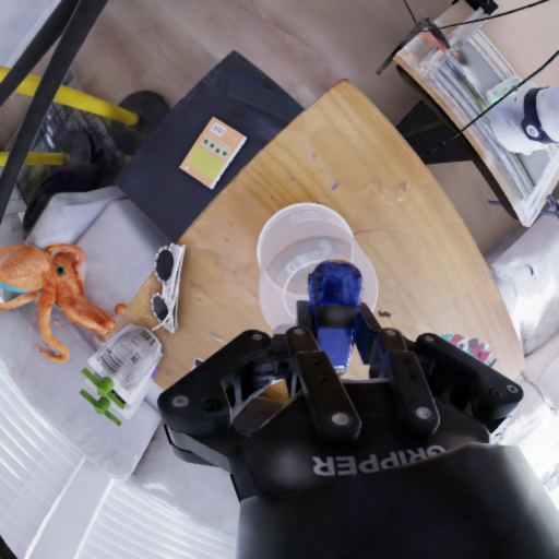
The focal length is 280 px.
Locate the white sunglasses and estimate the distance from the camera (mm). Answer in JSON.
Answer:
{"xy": [170, 268], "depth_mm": 313}

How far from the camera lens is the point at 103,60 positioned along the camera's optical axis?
3.123ft

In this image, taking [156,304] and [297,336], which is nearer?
[297,336]

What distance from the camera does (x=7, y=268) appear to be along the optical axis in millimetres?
518

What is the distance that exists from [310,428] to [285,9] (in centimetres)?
158.7

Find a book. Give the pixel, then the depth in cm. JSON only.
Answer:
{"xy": [213, 153], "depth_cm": 76.4}

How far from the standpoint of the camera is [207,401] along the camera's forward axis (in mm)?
75

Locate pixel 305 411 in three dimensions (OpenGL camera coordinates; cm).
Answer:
(0.8, -4.0, -7.7)

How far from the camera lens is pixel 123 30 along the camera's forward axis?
0.893m

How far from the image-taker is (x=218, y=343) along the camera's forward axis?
36.6 cm

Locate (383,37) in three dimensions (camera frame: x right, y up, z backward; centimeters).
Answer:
(51.2, 118.6, -91.2)

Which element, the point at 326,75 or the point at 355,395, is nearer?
the point at 355,395

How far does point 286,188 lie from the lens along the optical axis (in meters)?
0.300

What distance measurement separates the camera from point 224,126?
736 millimetres

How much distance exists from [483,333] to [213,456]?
1.484ft

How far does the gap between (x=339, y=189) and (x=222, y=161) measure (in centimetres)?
59.1

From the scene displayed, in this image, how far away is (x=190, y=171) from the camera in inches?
30.83

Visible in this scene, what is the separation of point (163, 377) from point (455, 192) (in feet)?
4.734

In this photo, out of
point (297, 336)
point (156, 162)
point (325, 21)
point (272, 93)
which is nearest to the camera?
point (297, 336)
